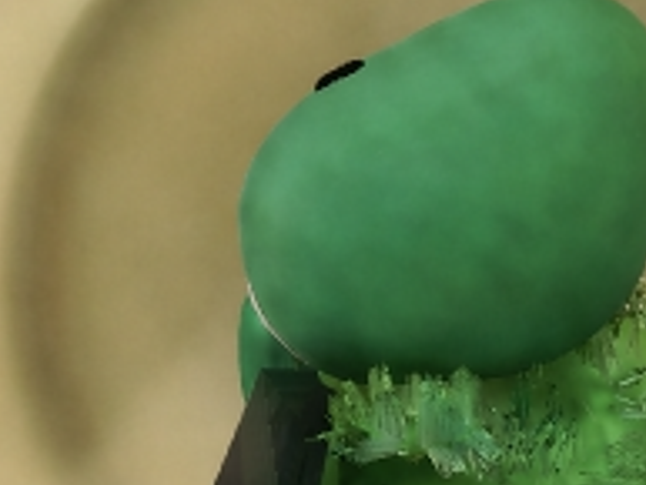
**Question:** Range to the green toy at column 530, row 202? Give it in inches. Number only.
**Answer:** 3.7

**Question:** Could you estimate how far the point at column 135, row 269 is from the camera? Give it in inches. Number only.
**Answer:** 6.3

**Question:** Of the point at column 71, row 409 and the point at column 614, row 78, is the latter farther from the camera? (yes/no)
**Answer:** no

